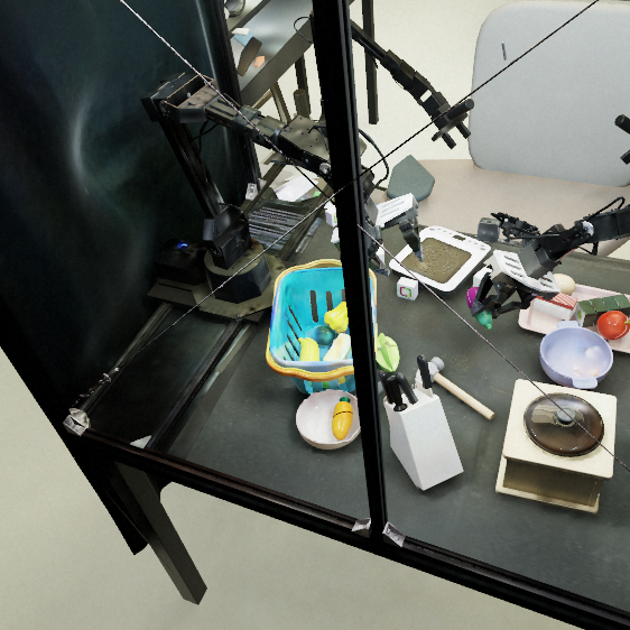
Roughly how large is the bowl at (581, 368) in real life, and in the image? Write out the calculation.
True size ≈ 12.2 cm
Edges: (544, 336), (605, 376)
Size in the image = √((605 - 544)² + (376 - 336)²) = 73 px
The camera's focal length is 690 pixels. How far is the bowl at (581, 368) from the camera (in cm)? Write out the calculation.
Distance from the camera = focal length · true size / size in the image = 690 · 12.2 / 73 = 115.3 cm
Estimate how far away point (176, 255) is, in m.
1.47
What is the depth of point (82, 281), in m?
1.22
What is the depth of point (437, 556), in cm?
101.0
